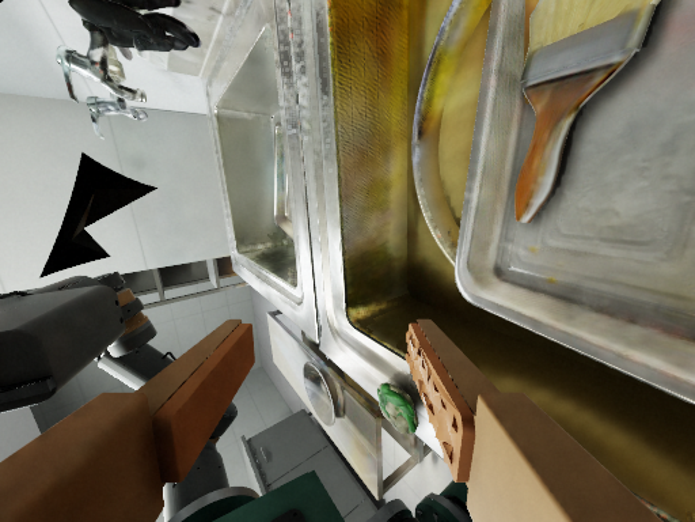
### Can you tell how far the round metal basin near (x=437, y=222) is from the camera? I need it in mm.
314 mm

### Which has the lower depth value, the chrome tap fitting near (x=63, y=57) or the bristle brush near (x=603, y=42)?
the bristle brush

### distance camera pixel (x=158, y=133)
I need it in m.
1.085 m

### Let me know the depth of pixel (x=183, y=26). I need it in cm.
40.7 cm

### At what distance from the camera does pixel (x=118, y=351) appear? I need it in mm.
322 mm

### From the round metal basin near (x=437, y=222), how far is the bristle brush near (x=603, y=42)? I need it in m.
0.181 m

